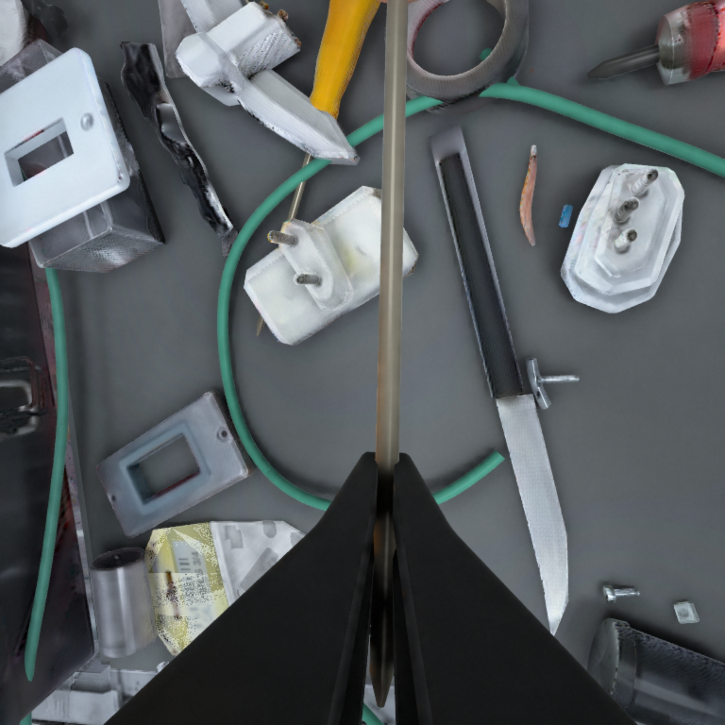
Tell me which of the yellow handled screwdriver at (345, 30) and the orange handled screwdriver at (398, 91) sits nearer to the lens. orange handled screwdriver
Estimate the distance that separates the yellow handled screwdriver at (345, 30) and the silver cylinder at (124, 631). I need it in inches. Digits only. 12.1
What distance separates the spot at pixel (51, 273) from the camera? I need it in inches. Digits only. 10.1
Measured from the camera, is the silver cylinder at (124, 631) farther than the red stubby screwdriver at (679, 38)? (Y/N) Y
distance from camera to the cream plug adapter at (332, 248)? I need it in inches. Digits only. 8.7
